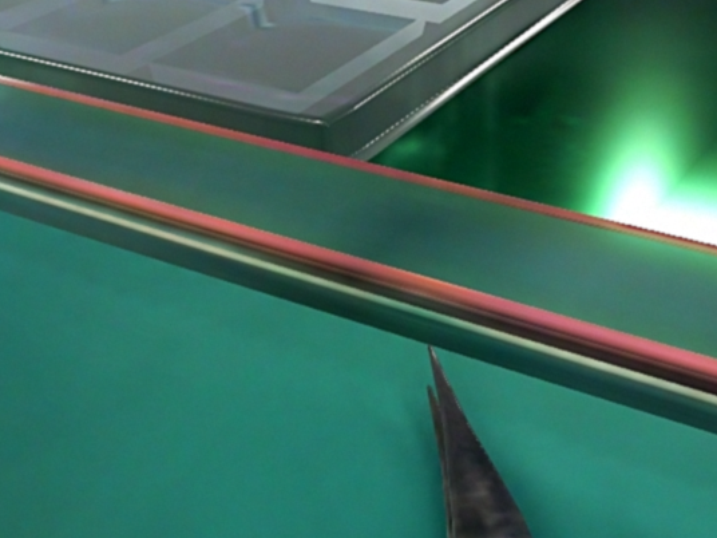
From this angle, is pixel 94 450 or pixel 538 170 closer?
pixel 94 450

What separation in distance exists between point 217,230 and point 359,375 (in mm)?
43

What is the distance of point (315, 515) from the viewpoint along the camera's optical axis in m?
0.15

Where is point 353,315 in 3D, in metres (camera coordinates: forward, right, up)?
(0.186, -0.001, -0.008)

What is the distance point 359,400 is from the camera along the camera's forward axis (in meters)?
0.17

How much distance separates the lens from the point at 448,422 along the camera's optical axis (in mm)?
145

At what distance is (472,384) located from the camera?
6.70 inches

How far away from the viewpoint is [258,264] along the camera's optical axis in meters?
0.19

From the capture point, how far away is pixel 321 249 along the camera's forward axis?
0.19 meters

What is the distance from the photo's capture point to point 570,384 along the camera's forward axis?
0.17m

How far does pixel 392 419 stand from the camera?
0.535 feet

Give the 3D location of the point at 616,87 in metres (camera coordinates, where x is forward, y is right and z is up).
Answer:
(0.281, 0.066, 0.046)

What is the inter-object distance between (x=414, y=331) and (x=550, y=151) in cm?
8.4

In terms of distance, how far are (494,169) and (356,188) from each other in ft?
0.14

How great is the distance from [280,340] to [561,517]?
0.193 feet

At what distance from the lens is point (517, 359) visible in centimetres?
17.2

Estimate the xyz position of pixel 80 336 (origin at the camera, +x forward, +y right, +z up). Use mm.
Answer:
(184, -46, -11)

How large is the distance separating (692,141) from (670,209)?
36 mm

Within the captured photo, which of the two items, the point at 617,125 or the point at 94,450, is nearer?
the point at 94,450

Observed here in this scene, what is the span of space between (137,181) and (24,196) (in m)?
0.02

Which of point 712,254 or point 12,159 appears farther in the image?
point 12,159

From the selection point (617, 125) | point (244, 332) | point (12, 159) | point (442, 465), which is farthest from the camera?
point (617, 125)

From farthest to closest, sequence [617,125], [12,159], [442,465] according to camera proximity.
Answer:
[617,125], [12,159], [442,465]
